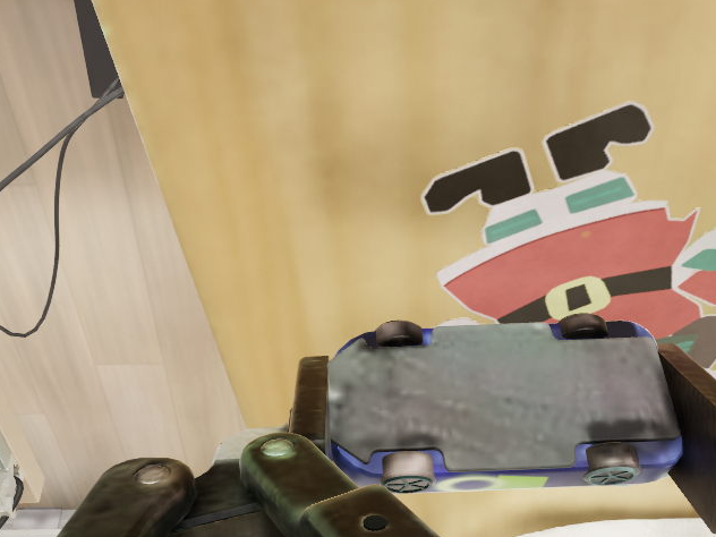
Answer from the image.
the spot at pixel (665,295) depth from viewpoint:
19.4 centimetres
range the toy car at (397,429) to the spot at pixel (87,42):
100.6 centimetres
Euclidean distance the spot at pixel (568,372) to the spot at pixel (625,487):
14.1 centimetres
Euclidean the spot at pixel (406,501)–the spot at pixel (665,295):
11.9 centimetres
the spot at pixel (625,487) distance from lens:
26.8 centimetres
